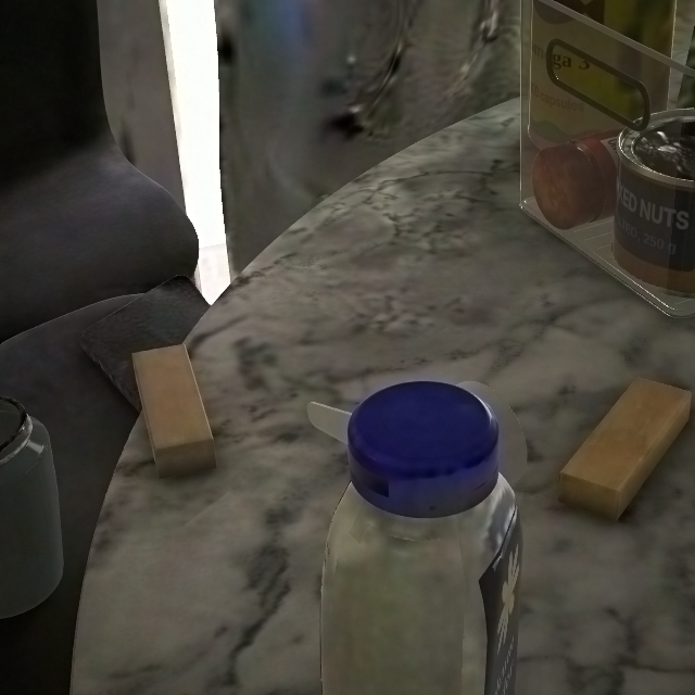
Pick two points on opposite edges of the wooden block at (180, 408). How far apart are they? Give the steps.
True size ≈ 2.5 cm
Opposite edges: (144, 417), (202, 404)
Apparent size = √((202 - 144)² + (417 - 404)²) = 59 px
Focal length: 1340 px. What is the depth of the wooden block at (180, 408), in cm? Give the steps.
Depth = focal length × true size / apparent size = 1340 × 2.5 / 59 = 56.8 cm
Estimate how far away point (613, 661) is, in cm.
45.8
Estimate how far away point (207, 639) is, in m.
0.48
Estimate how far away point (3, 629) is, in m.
0.91
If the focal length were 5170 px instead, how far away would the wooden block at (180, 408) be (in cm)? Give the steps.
Depth = focal length × true size / apparent size = 5170 × 2.5 / 59 = 219.1 cm
